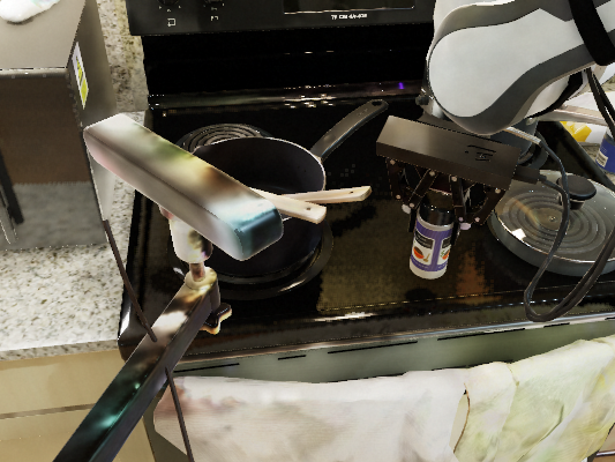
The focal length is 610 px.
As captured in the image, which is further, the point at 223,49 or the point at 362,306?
the point at 223,49

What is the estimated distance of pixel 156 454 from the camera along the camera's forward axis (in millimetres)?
881

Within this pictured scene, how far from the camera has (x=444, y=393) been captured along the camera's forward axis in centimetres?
75.7

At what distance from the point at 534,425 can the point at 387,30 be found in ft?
2.466

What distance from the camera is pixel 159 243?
2.878 feet

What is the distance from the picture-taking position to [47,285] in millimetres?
888

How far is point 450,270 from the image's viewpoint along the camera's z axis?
838 millimetres

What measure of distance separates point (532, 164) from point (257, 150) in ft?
1.532

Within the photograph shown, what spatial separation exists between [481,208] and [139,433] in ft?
2.188

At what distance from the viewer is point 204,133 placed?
107.8 centimetres

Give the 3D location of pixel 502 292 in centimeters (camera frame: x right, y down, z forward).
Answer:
(25.5, 8.1, 80.0)

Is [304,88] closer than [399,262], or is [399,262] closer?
[399,262]

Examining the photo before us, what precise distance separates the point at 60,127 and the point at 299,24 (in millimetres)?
468

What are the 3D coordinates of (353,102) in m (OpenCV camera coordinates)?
(0.090, -0.250, 1.188)

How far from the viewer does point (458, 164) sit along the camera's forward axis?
1.878ft

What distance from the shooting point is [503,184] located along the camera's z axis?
56.8cm

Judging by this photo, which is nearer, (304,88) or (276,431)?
(276,431)
